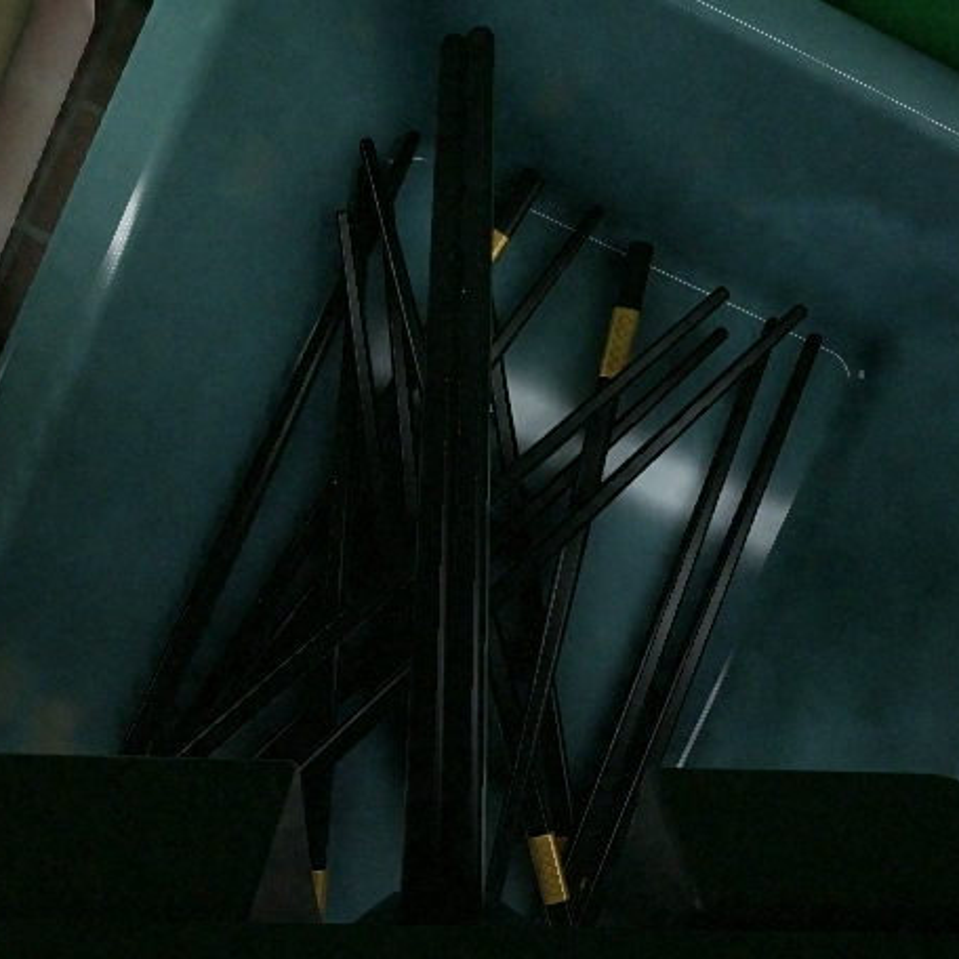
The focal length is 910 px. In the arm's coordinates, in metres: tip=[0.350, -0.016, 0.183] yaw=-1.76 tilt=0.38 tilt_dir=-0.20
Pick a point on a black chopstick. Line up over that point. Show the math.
Black chopstick: pixel (564, 535)
Where the gripper would land: (439, 717)
Error right in the image ≈ 0.032 m
Error up in the image ≈ 0.054 m
Image right, in the arm's axes = (cos(yaw), sin(yaw)) = (cos(-1.76), sin(-1.76)) = (-0.188, -0.982)
Image up, in the arm's axes = (-sin(yaw), cos(yaw)) = (0.982, -0.188)
Move = error right * image right + error up * image up = 0.032 * (-0.188, -0.982) + 0.054 * (0.982, -0.188) = (0.047, -0.042) m
New position = tip + move = (0.350, -0.016) + (0.047, -0.042) = (0.397, -0.058) m
Distance to move = sqrt(0.047^2 + (-0.042)^2) = 0.063 m
Already lined up (within 0.02 m)? 0.063 >= 0.02, so no
